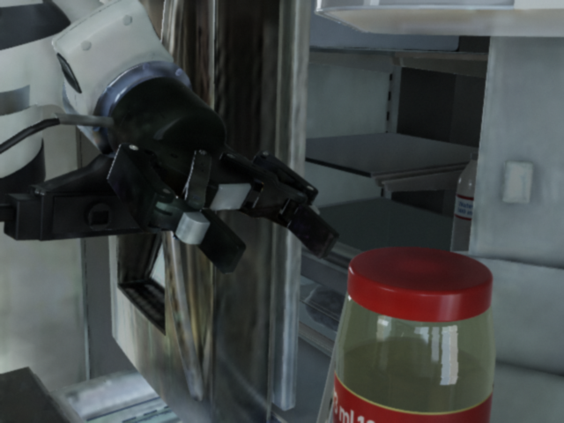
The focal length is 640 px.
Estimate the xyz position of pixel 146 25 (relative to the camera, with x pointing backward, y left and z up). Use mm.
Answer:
(-436, 93, 127)

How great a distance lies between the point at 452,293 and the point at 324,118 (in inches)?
49.28

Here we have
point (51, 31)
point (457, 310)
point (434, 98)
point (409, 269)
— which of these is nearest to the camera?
point (457, 310)

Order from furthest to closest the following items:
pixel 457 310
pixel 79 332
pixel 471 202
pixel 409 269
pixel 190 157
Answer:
pixel 79 332 > pixel 471 202 > pixel 190 157 > pixel 409 269 > pixel 457 310

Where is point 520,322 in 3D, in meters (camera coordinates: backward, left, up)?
(-0.515, -0.193, -0.089)

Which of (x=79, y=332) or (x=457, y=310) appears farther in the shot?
(x=79, y=332)

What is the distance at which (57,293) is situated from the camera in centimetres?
165.5

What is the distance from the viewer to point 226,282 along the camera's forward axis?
89.8cm

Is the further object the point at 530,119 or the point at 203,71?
the point at 203,71

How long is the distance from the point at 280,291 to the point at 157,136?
0.55 metres

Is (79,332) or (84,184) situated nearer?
(84,184)

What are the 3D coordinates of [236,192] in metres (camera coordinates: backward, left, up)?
(-0.430, 0.031, 0.013)

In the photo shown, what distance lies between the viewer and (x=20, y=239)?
17.37 inches

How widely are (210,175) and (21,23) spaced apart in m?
0.18

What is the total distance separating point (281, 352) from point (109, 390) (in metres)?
0.45

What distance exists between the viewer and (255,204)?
1.492ft

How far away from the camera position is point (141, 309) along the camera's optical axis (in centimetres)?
112.0

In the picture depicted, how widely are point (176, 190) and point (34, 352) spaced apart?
4.634ft

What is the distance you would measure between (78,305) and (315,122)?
802mm

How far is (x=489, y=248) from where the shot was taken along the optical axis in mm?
519

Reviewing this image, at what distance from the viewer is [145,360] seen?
44.61 inches

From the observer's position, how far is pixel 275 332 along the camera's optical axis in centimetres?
97.1

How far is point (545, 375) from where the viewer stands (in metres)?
0.51
